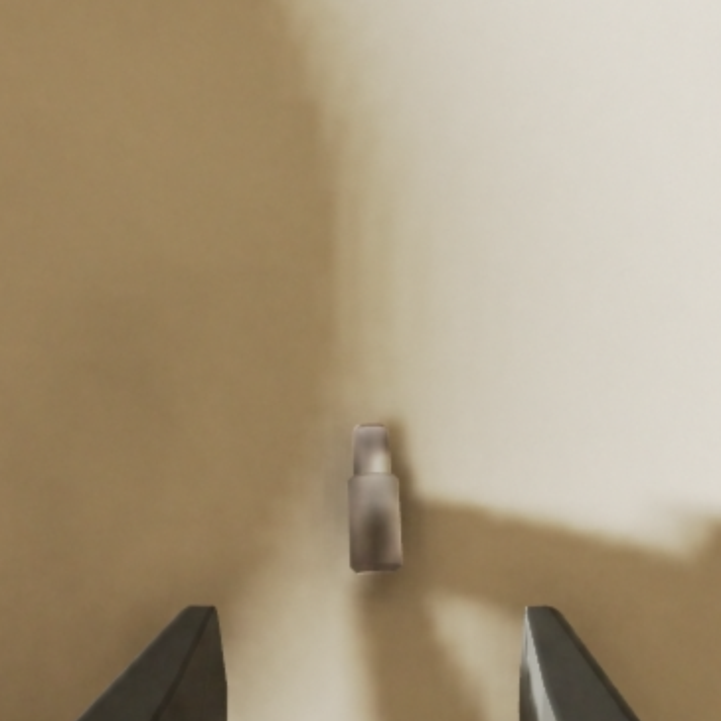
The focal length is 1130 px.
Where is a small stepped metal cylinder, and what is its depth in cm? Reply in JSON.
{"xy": [364, 510], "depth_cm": 14.4}
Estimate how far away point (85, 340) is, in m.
0.157
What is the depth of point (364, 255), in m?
0.160
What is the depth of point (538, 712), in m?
0.096
